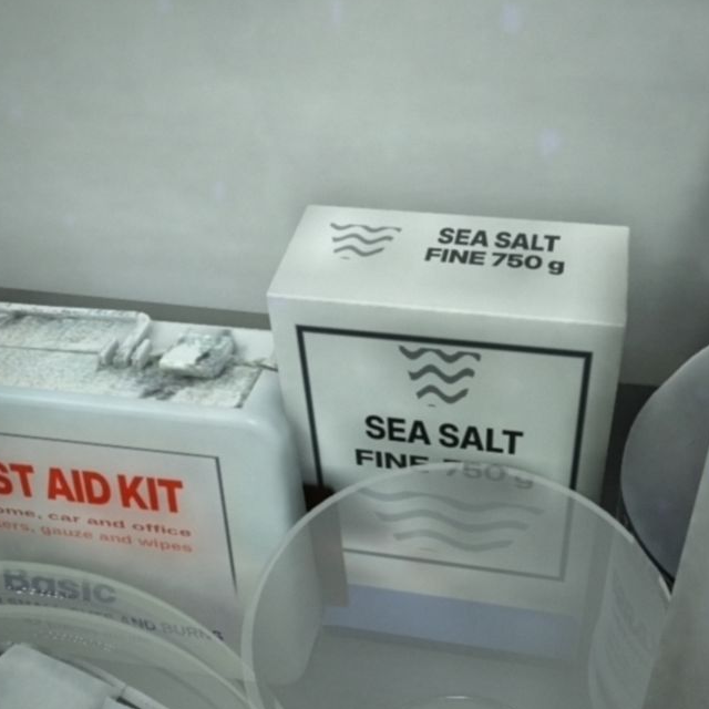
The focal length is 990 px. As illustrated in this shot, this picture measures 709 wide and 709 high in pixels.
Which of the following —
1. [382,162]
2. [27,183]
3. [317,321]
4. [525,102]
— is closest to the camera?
[317,321]

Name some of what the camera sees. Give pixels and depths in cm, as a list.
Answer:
- white sea salt box (412, 319): 27.4 cm

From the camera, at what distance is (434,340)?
0.28 m

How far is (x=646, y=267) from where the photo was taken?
337 mm

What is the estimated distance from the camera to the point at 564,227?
29.5 centimetres

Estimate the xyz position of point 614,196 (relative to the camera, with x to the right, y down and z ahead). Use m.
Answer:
(0.085, -0.052, 0.322)

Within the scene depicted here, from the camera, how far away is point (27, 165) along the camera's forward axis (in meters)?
0.37

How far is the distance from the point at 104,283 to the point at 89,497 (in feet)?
0.34

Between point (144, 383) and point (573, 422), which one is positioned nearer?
point (573, 422)

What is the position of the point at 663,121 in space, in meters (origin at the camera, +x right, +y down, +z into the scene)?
(0.094, -0.071, 0.301)

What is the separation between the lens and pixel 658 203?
1.049ft

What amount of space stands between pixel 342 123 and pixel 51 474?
0.498 ft

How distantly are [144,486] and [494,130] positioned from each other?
0.532ft

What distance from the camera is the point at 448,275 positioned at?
0.922 ft

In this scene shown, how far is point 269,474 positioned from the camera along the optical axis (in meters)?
0.31

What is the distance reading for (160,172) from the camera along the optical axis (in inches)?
14.13

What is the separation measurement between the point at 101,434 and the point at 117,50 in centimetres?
12.7

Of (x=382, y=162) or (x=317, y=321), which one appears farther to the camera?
(x=382, y=162)
